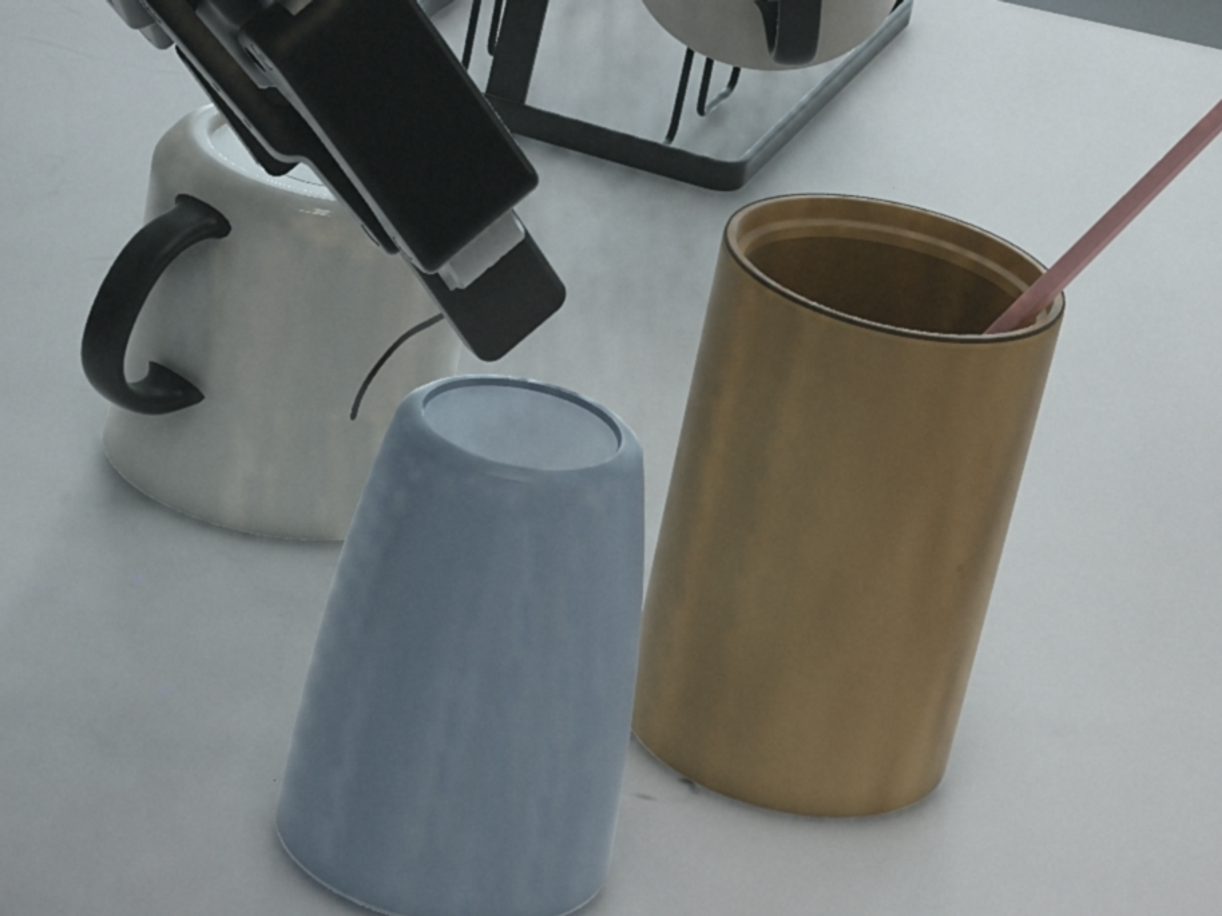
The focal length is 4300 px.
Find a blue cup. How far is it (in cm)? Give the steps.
Position in the image: (511, 508)
Endpoints: (320, 620), (636, 683)
Apparent size = √((636 - 320)² + (683 - 620)²) = 322 px
Real size ≈ 7.1 cm
Distance = focal length × real size / apparent size = 4300 × 7.1 / 322 = 94.8 cm
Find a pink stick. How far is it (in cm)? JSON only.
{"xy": [1191, 147], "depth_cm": 98.5}
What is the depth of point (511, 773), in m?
0.941
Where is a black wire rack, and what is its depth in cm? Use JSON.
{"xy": [702, 170], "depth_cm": 140.2}
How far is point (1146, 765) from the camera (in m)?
1.100
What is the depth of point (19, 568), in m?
1.070
